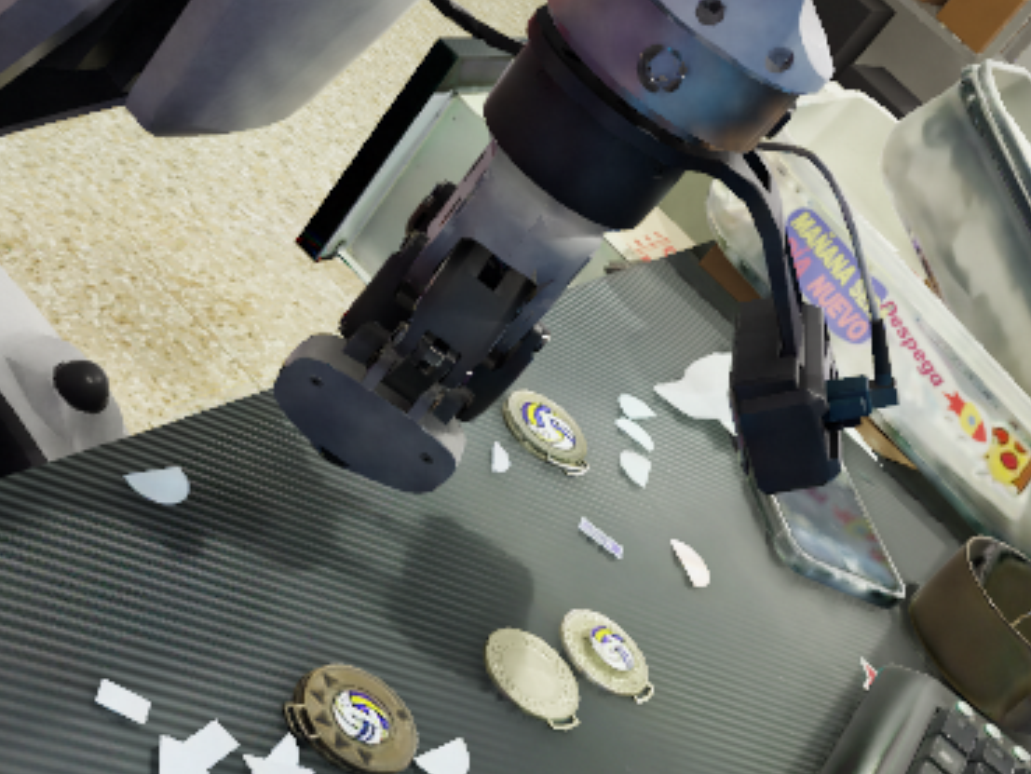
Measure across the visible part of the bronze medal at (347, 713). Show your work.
True size: about 3.8 cm
Opposite edges: (304, 683), (413, 758)
Size in pixels = sqrt((413 - 304)^2 + (758 - 683)^2) = 132 px
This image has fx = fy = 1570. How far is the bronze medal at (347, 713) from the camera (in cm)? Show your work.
Distance from the camera = focal length * true size / size in pixels = 1570 * 3.8 / 132 = 45.2 cm
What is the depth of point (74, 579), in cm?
42.3
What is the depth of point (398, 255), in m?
0.442
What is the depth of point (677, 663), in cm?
57.7
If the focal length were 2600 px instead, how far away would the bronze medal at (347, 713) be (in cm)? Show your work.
Distance from the camera = focal length * true size / size in pixels = 2600 * 3.8 / 132 = 74.8 cm
